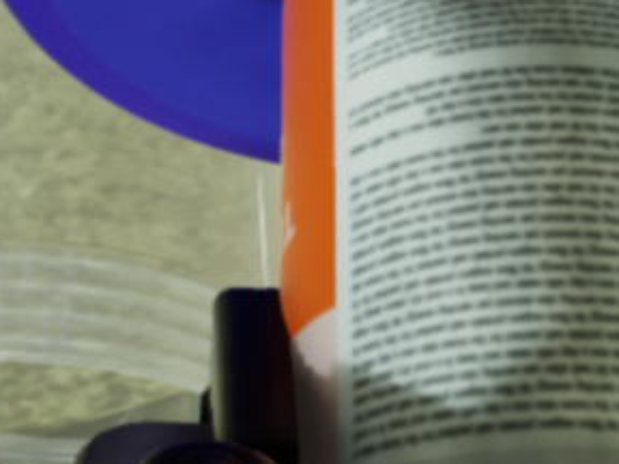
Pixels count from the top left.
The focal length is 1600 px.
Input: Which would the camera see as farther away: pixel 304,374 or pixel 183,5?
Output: Pixel 183,5.
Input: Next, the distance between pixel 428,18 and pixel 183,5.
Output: Best guess: 57 millimeters.
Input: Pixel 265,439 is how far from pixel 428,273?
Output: Estimated: 21 millimeters.
